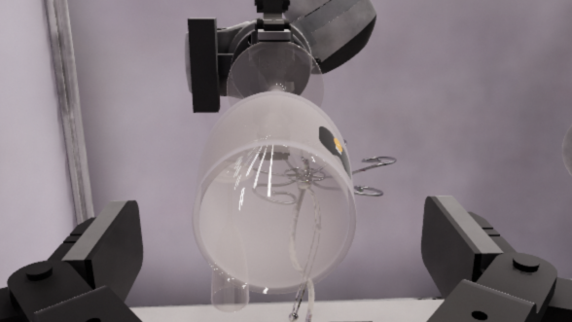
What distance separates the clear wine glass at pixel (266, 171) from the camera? Around 23.6 cm
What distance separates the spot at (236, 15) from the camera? Around 83.5 cm
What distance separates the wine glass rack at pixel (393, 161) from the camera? Around 64.8 cm
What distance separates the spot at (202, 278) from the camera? Around 99.3 cm
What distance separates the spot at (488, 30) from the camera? Around 86.4 cm
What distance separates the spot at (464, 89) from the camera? Around 89.6 cm
